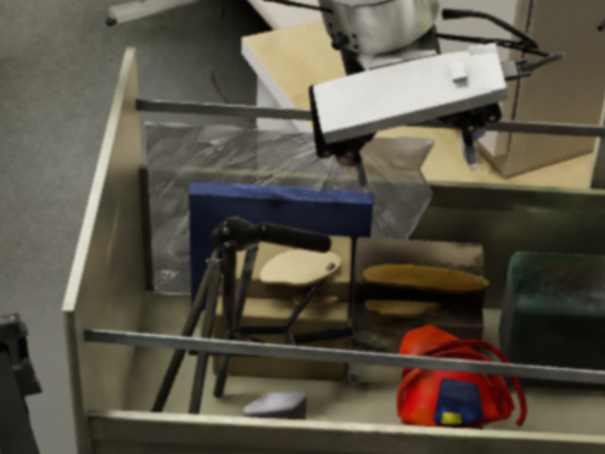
depth of the small black tripod at (219, 265)
Give it in metres. Roughly is fine.
Around 1.3 m.
depth of point (153, 392)
Give it in metres. Roughly is fine.
Around 1.4 m.
depth of point (548, 203)
Give it in metres. Roughly is fine.
Around 1.4 m.
